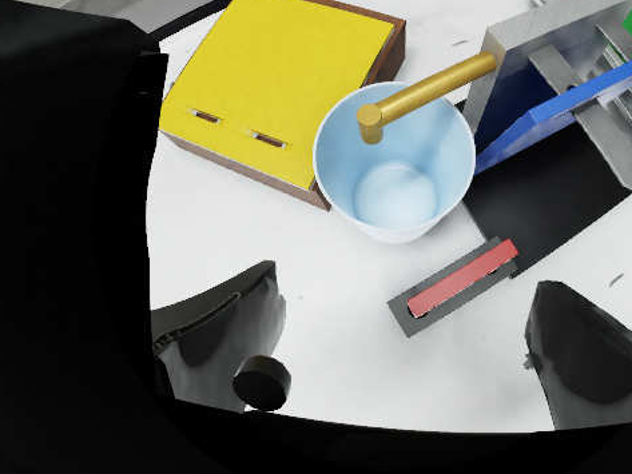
- measured distance the blue plate at (612, 83) to the red bar at (425, 299): 12.7 centimetres.
- shallower of point (346, 99) and the blue plate at (612, 83): The blue plate at (612, 83).
- farther from camera (point (302, 359) vs point (453, 159)): Point (302, 359).
- camera range to the red bar at (425, 299): 18.5 centimetres.
- point (445, 107) camera depth: 18.5 centimetres.
- depth order point (404, 305) vs point (442, 78) - farther: Point (404, 305).
- depth reading for point (135, 326): 1.6 centimetres.
